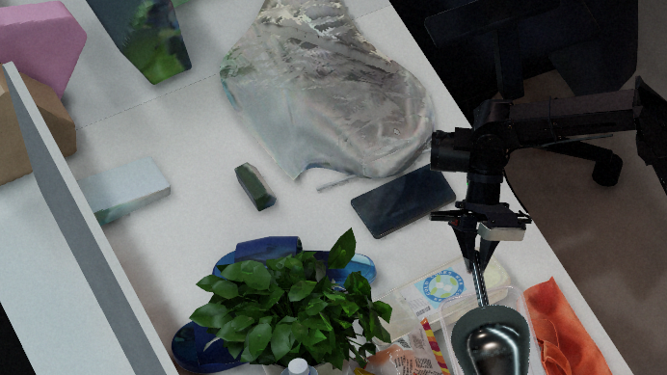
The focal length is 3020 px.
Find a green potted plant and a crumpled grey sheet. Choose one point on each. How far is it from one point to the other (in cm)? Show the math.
Green potted plant: at (299, 318), depth ≈ 463.3 cm
Crumpled grey sheet: at (295, 69), depth ≈ 517.1 cm
Difference in the image plane ≈ 43.3 cm
Depth difference = 517.1 - 463.3 = 53.8 cm
Total distance = sqrt(difference in the image plane^2 + depth difference^2) = sqrt(43.3^2 + 53.8^2) = 69.1 cm
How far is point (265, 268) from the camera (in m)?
4.676
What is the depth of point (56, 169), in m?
4.711
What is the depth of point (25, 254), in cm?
502.6
